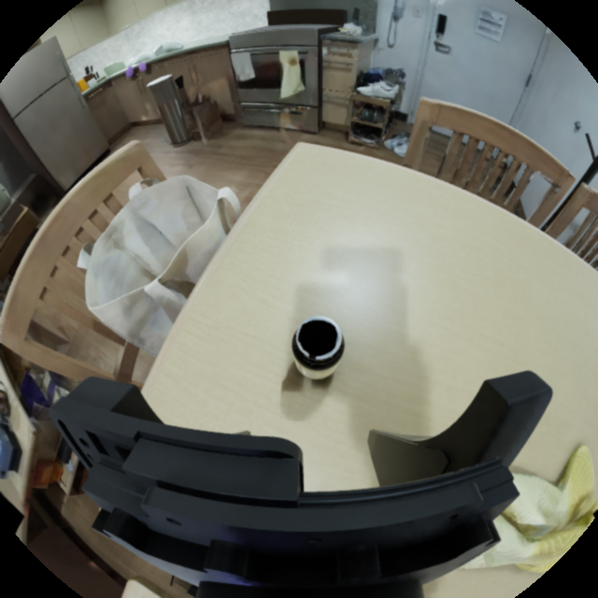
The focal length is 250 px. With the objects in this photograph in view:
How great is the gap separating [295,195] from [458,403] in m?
0.379

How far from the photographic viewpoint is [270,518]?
23 mm

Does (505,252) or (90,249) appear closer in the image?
(505,252)

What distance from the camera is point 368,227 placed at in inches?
13.94

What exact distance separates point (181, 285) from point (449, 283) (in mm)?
395

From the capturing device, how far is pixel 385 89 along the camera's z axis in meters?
1.256

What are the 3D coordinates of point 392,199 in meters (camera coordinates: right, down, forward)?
(0.156, -0.165, 0.379)

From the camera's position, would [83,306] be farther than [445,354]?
Yes

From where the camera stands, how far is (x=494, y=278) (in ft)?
1.016

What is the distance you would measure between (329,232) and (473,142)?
506mm

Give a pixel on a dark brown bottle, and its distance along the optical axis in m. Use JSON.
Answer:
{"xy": [324, 351], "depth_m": 0.276}

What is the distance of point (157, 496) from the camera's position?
0.024 metres

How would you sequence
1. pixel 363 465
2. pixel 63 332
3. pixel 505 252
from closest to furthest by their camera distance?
1. pixel 363 465
2. pixel 505 252
3. pixel 63 332

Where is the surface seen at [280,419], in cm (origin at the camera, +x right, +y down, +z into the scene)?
(-2.0, 12.9, 25.1)

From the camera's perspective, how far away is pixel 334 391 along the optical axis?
26.2cm

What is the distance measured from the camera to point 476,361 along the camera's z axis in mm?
262

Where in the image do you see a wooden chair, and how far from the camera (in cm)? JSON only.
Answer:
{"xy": [462, 126], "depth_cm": 42.0}

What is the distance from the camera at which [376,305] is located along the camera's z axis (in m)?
0.302

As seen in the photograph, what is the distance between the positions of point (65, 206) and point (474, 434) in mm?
571
